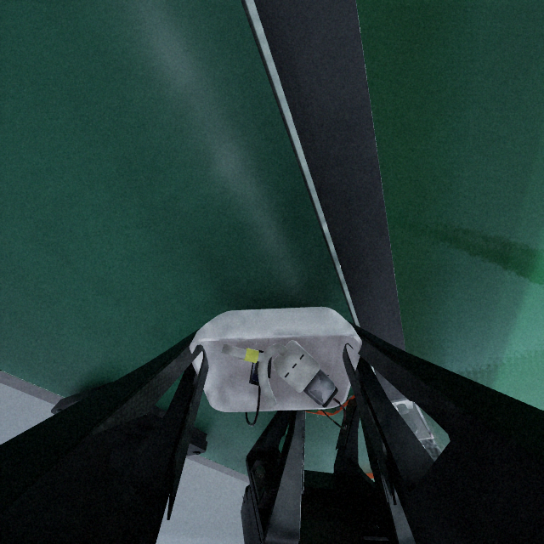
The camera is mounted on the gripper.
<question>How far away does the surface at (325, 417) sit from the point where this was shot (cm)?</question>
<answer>Its depth is about 26.0 centimetres.</answer>
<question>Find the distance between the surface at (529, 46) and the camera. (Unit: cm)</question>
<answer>Roughly 7.8 centimetres.</answer>
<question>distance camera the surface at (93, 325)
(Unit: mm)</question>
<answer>Looks like 152 millimetres.</answer>
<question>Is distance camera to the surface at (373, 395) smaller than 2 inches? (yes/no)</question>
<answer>No</answer>
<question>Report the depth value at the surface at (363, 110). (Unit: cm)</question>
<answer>Somewhere near 8.5 centimetres.</answer>
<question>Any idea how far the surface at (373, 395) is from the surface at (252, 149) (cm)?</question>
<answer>Best guess: 13.2 centimetres.</answer>
